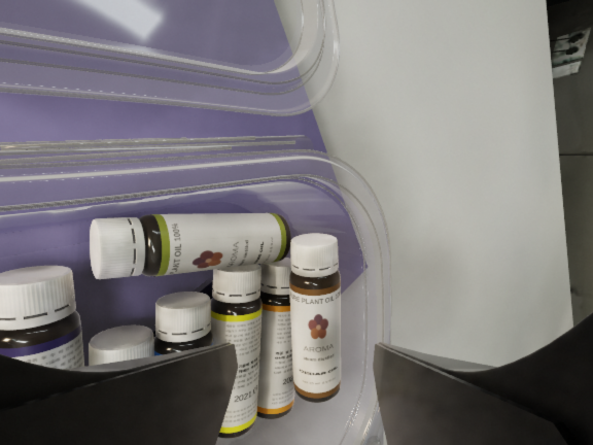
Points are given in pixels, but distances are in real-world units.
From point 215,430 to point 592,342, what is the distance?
0.10m

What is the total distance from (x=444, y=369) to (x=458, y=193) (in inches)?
11.23

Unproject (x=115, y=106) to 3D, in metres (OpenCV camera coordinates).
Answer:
(-0.068, -0.044, 0.138)

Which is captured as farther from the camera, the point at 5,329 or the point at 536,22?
the point at 536,22

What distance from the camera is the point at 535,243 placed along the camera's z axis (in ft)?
1.49

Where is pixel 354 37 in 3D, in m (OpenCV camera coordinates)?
(0.036, -0.112, 0.208)

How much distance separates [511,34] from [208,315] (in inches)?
15.05

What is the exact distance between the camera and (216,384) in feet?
0.33

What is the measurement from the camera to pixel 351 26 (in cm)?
20.6

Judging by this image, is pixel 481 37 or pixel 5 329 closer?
pixel 5 329

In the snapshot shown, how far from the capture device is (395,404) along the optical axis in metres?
0.09

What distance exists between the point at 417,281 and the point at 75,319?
0.24 m

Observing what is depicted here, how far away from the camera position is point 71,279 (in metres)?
0.12

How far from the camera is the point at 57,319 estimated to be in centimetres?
11.6

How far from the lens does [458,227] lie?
317mm

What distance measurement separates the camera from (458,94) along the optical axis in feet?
0.94

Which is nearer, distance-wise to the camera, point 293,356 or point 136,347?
point 136,347
